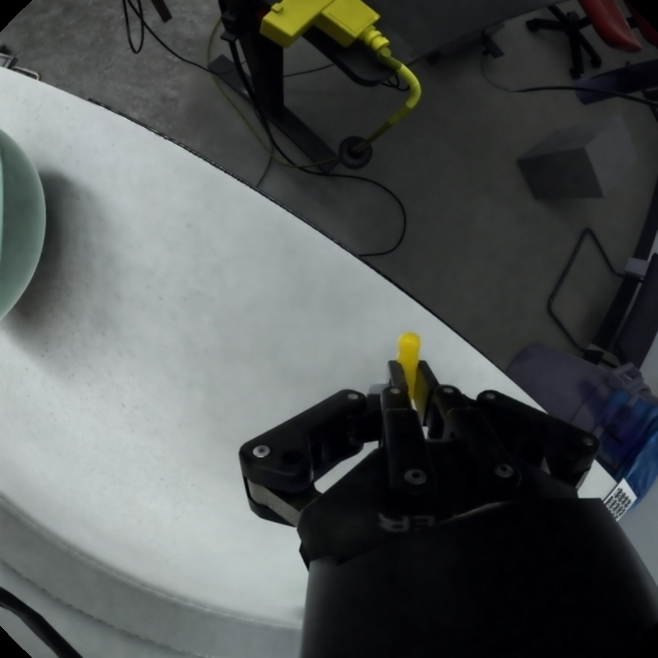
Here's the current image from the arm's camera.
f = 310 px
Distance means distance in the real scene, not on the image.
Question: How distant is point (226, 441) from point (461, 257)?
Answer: About 1134 mm.

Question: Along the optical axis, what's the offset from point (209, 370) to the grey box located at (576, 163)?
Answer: About 499 mm.

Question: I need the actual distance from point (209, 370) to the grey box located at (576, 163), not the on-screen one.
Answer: I get 1258 mm.

